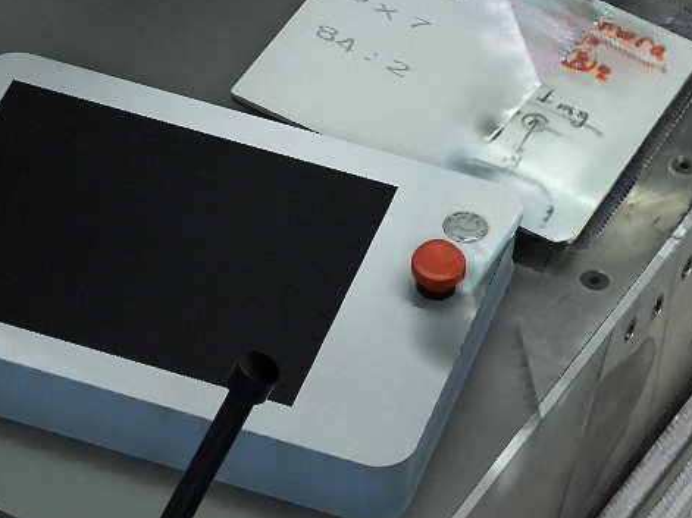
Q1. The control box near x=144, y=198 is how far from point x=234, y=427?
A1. 0.33m.

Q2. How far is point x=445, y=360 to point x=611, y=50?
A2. 0.31m.

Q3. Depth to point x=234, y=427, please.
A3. 2.12m.

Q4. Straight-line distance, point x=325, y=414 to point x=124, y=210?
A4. 0.19m.

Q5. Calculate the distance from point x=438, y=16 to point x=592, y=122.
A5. 0.12m.

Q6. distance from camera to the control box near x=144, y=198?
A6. 2.42m.

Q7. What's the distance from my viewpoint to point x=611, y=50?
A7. 2.58m.

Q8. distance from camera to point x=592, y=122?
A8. 2.54m.

